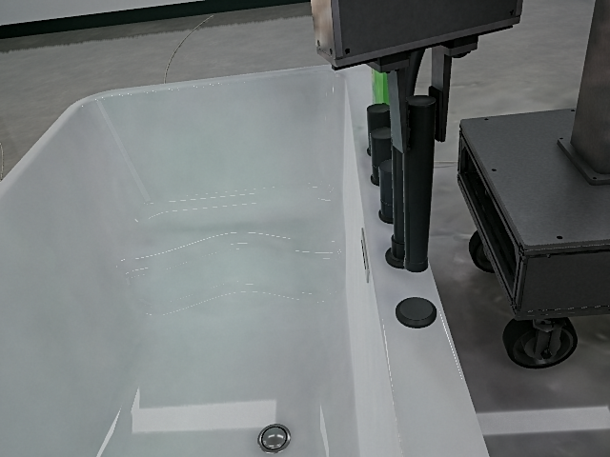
- which one is more distant the spot at pixel <577, 133> or the hand shower at <425, 122>
1. the spot at pixel <577, 133> 2. the hand shower at <425, 122>
- 1
- I want to know how far the spot at pixel <581, 90> is from the camera.
1. 214.3 cm 2. 106.6 cm
- 2
- How much distance separates the camera from the spot at pixel <445, 85>?
1. 15.3 cm 2. 46.8 cm 3. 26.8 cm
- 2
- Find the difference in distance from the camera, the spot at pixel <602, 47> versus the spot at pixel <397, 201>.
1. 32.3 cm 2. 20.1 cm 3. 7.8 cm 4. 12.6 cm
- 1
- Find the depth of the spot at pixel <546, 338>.
1. 196.8 cm 2. 110.7 cm 3. 349.8 cm
- 2
- What distance is the spot at pixel <491, 253> from the camera at?
1. 77.4 cm 2. 113.6 cm
- 2
- Please compute the straight-line distance between the spot at pixel <445, 85> and the hand shower at <425, 122>.
1. 3.5 cm 2. 7.1 cm 3. 0.8 cm 4. 1.7 cm
- 1
- How much distance lies between the spot at pixel <577, 133> and the spot at pixel <491, 253>, point to point?
1. 18.5 cm 2. 29.6 cm
- 2
